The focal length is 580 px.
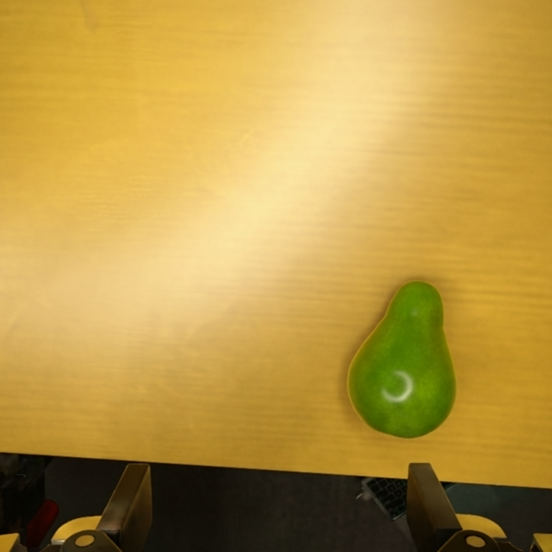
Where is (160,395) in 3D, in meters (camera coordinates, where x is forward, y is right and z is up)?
(0.412, -0.081, -0.084)

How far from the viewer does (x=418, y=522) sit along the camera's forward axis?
180mm

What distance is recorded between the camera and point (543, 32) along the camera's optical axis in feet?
1.171

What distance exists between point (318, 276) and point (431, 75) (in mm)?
145

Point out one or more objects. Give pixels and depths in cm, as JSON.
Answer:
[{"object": "green pear", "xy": [420, 387], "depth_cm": 33.5}]

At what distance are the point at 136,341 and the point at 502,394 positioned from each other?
0.837ft

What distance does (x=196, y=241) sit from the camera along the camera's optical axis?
39.0 cm

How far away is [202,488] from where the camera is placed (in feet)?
4.115

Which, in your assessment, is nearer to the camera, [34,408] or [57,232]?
[57,232]

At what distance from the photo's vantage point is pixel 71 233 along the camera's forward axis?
39.2 centimetres

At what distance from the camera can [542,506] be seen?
123.3cm

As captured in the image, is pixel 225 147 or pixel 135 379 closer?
pixel 225 147

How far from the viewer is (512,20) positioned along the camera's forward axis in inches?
14.02

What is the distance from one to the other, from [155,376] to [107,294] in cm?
6.7

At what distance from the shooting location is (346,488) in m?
1.242

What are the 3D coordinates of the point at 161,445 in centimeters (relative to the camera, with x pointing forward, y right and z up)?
(42.0, -8.2, -12.2)

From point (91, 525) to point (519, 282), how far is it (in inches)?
12.40

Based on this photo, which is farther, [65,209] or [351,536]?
[351,536]
